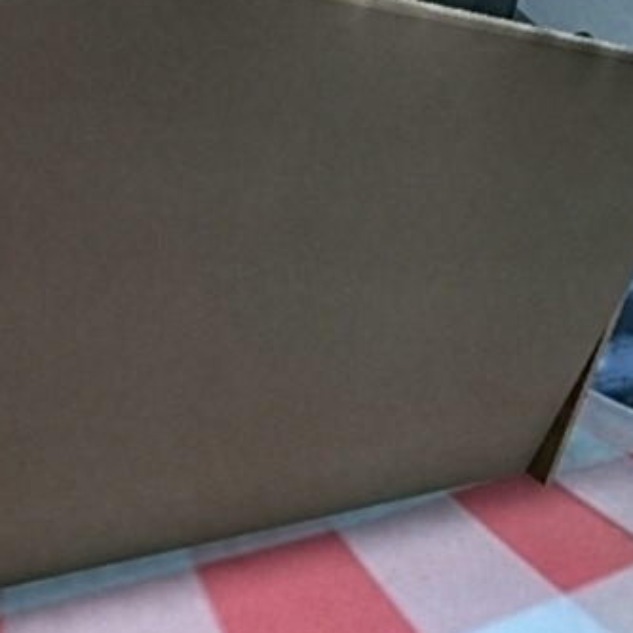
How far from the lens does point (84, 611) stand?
0.09 meters

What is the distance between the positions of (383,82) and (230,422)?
0.205 ft

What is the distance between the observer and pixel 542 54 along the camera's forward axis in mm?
102

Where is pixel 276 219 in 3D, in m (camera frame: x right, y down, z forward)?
(-0.007, -0.012, 0.091)

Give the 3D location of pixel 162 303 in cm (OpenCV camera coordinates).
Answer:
(-2.6, 0.1, 8.7)

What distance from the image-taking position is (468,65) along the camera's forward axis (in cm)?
9.7

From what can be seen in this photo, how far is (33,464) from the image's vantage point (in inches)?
3.36

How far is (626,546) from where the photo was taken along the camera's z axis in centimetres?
12.9

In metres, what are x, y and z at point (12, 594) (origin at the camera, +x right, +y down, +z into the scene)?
(-0.067, 0.060, 0.090)

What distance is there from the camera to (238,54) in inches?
3.19

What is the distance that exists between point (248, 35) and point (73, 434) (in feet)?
0.22

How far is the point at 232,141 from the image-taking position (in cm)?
8.4

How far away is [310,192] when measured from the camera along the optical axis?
0.303 feet

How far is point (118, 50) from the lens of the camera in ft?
0.24
